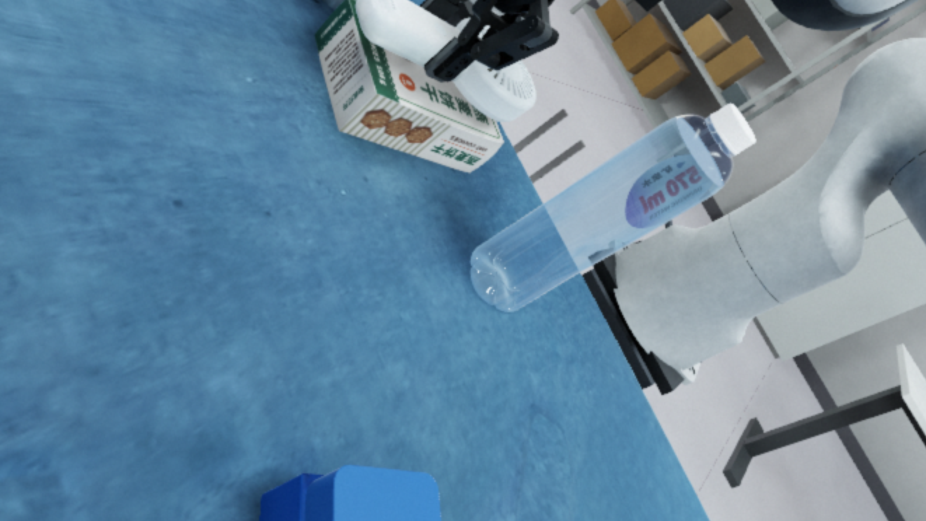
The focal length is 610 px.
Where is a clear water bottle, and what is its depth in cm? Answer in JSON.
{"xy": [675, 154], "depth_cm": 39.6}
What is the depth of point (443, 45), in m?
0.46
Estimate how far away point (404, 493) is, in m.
0.28
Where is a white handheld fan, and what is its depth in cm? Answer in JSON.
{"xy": [395, 24], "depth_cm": 42.1}
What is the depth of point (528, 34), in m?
0.40
